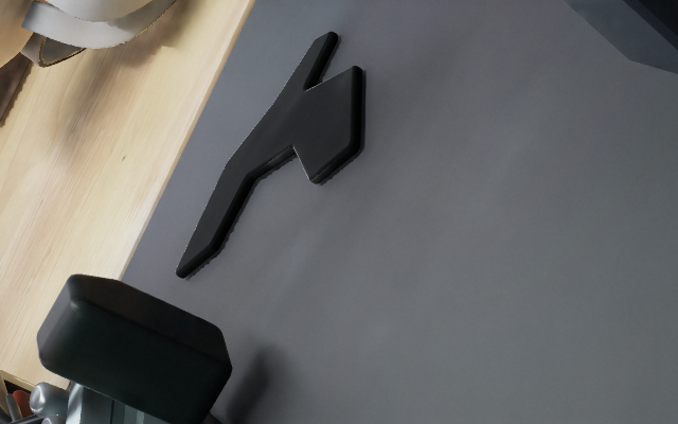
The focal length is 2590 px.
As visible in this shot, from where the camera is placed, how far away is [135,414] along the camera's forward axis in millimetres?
650

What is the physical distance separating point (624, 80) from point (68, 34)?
378mm

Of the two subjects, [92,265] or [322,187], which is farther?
[92,265]

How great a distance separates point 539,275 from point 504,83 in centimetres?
7.2

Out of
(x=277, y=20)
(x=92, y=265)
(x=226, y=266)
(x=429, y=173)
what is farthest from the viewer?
(x=92, y=265)

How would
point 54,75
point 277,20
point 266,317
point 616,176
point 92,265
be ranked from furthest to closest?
1. point 54,75
2. point 92,265
3. point 277,20
4. point 266,317
5. point 616,176

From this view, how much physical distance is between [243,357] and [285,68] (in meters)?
0.10

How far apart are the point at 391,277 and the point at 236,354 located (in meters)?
0.08

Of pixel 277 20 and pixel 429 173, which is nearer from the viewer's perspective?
pixel 429 173

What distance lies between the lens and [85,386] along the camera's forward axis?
61.6cm

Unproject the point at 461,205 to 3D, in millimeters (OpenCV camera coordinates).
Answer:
(27, -2, 572)

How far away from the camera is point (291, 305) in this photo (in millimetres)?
640

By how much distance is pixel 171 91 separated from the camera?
0.84m

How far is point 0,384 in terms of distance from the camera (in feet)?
2.46

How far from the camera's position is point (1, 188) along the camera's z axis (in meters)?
0.99

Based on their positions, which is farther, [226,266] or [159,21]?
[159,21]

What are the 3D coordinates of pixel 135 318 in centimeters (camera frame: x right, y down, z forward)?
(-4.9, 2.5, 61.5)

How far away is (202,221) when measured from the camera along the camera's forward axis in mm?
720

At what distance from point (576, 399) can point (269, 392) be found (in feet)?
0.51

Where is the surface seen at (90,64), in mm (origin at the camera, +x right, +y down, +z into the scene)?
(-91, -54, 948)

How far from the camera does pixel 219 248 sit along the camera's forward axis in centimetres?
70.8

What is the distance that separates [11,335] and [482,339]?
38.4 cm

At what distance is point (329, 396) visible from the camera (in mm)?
592
